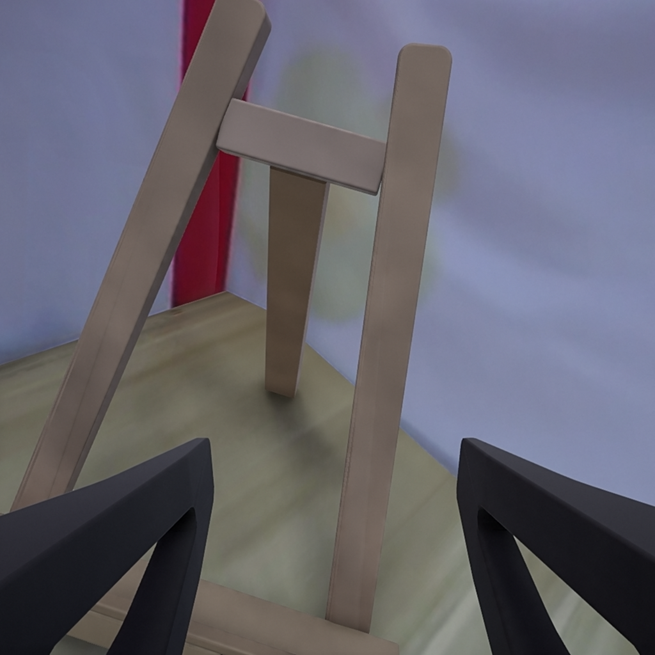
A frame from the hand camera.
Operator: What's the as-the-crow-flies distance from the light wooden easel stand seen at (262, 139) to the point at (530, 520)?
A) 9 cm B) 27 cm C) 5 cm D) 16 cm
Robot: D
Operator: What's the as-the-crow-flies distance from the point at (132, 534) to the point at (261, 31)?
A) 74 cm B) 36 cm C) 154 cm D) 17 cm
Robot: D
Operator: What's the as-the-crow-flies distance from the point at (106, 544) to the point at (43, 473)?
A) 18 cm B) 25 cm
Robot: A
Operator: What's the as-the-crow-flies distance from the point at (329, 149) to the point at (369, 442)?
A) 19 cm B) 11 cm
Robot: B
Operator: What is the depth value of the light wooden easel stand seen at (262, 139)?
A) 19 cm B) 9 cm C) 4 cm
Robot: A
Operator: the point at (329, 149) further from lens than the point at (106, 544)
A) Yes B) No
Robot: A
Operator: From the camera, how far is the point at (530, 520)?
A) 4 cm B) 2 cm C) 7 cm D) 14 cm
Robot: C
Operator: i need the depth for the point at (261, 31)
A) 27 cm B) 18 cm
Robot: B
